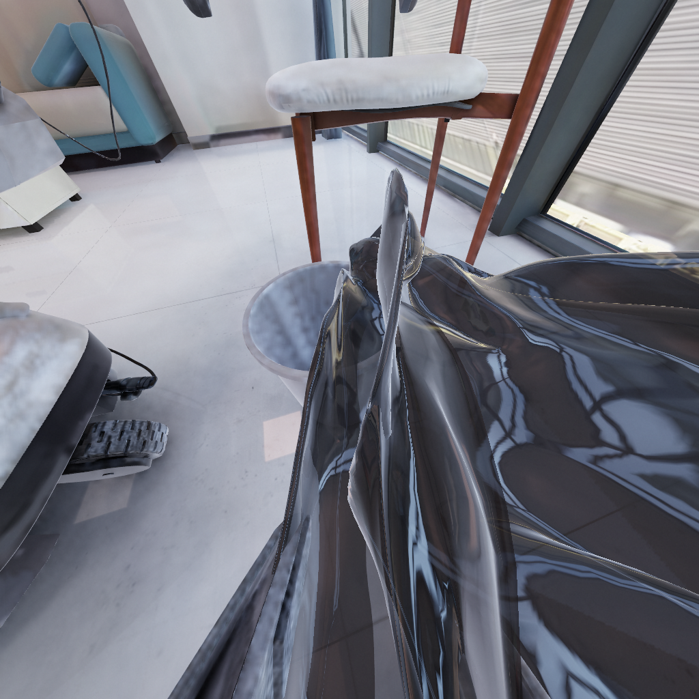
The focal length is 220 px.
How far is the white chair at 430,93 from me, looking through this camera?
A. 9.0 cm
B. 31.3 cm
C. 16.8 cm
B
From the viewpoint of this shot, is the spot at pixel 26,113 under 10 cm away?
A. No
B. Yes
A
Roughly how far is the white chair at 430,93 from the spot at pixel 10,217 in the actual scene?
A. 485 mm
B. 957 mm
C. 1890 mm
C
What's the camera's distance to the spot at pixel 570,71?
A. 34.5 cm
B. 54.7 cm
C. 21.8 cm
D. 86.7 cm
B
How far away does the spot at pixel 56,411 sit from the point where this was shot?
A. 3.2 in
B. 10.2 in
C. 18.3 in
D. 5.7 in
B
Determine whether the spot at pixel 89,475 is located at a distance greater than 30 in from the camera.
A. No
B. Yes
A
